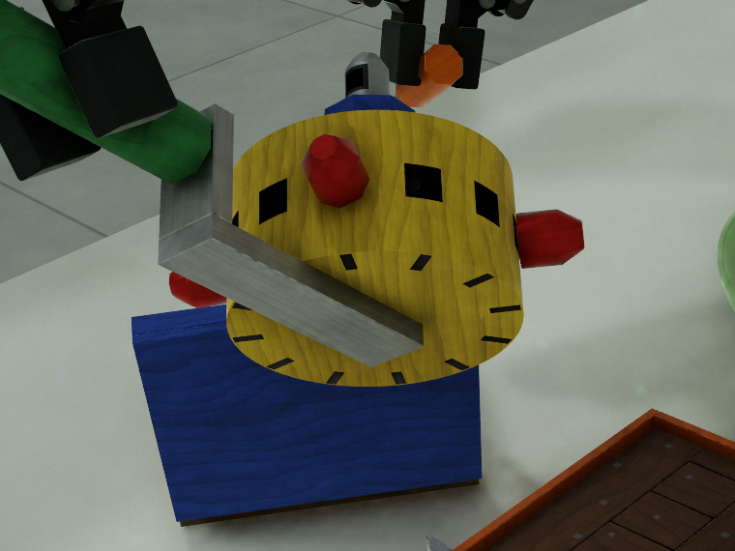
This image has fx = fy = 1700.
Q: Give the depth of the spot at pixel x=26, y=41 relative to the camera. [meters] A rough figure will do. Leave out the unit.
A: 0.32
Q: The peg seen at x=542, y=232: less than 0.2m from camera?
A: No.
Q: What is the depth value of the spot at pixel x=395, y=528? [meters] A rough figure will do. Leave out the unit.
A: 0.53
